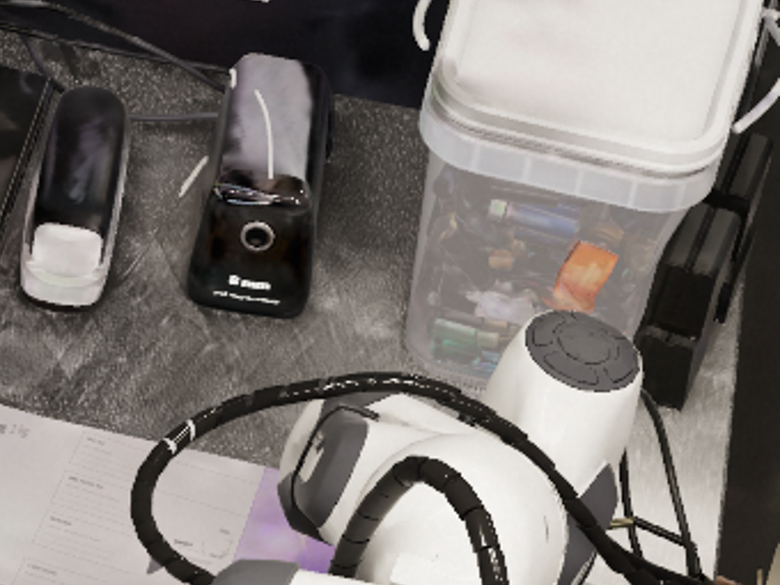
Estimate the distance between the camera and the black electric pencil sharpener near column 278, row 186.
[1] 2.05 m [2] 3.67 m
2

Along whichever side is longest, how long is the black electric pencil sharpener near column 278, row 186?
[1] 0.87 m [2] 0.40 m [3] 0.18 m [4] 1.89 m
3

